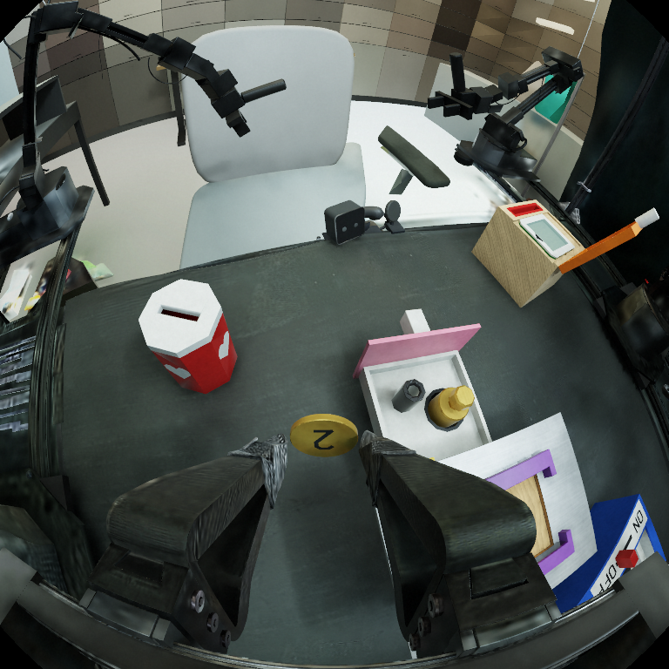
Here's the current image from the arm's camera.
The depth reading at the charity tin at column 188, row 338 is 202 mm.
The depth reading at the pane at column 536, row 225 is 339 mm.
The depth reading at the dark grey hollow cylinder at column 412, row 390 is 238 mm.
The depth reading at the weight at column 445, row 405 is 235 mm.
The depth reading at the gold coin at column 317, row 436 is 118 mm.
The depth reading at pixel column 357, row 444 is 264 mm.
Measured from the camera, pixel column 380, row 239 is 407 mm away.
